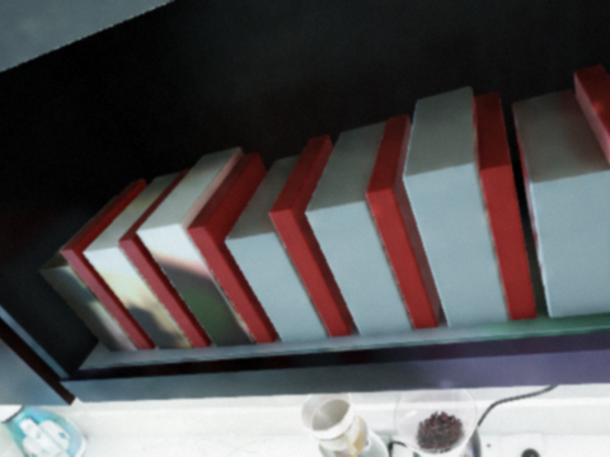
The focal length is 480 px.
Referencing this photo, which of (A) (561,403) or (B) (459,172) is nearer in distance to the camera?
(B) (459,172)

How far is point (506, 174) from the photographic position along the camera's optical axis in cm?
34.5

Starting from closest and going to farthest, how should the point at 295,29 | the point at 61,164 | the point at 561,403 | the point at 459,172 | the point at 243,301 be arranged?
the point at 459,172 < the point at 243,301 < the point at 295,29 < the point at 61,164 < the point at 561,403

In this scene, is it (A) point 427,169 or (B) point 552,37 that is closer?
(A) point 427,169

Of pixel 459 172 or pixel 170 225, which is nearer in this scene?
pixel 459 172

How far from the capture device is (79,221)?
67.5 centimetres

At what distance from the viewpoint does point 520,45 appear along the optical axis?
1.816 feet

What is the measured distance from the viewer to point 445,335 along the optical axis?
1.465ft

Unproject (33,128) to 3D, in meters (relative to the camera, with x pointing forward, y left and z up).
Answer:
(0.636, 0.347, 0.128)

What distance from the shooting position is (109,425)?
1.440 metres

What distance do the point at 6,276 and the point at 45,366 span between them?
0.450 ft

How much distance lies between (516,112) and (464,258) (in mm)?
160

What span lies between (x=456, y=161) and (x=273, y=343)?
11.50 inches

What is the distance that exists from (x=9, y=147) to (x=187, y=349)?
0.327 m

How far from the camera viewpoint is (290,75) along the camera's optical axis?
0.653 metres

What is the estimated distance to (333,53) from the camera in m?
0.620

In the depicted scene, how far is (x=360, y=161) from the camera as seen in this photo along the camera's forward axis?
45.2 centimetres

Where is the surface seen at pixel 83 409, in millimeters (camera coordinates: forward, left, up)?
(1450, 650, -534)

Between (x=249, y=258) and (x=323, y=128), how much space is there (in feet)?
0.973

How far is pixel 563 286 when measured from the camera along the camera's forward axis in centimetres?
39.1

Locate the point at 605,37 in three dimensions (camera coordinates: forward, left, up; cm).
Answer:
(52.5, -34.4, 21.9)

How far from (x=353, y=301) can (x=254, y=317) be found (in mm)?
116

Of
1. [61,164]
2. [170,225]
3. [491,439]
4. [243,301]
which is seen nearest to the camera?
[170,225]
